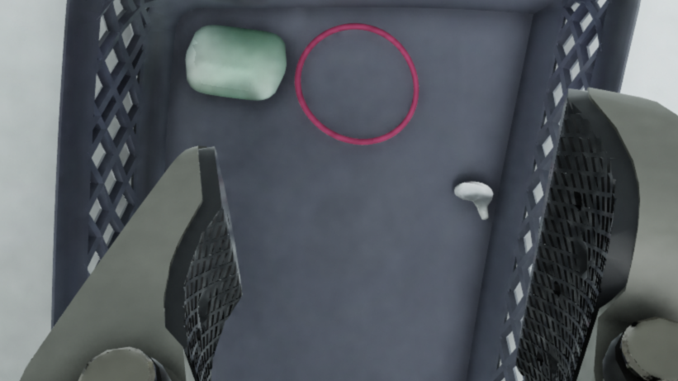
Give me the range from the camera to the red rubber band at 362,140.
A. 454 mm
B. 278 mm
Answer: B. 278 mm
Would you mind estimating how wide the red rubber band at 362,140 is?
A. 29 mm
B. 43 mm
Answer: B. 43 mm
